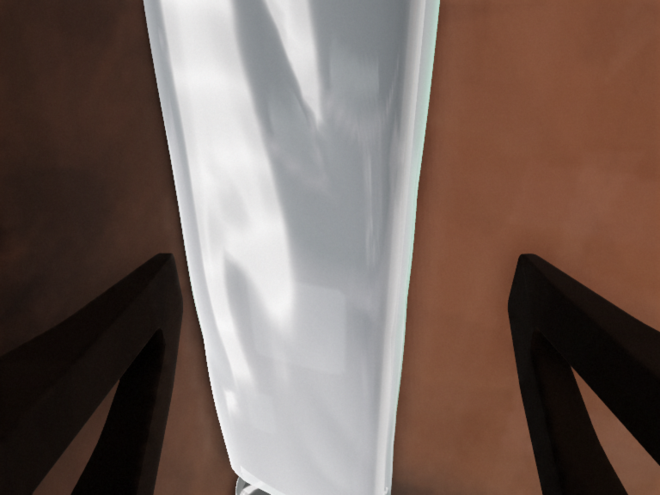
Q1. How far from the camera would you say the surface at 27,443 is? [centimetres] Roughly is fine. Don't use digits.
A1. Seven centimetres.

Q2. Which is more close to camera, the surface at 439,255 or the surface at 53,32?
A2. The surface at 53,32.

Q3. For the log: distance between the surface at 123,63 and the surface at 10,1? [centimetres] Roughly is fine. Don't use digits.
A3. Three centimetres.

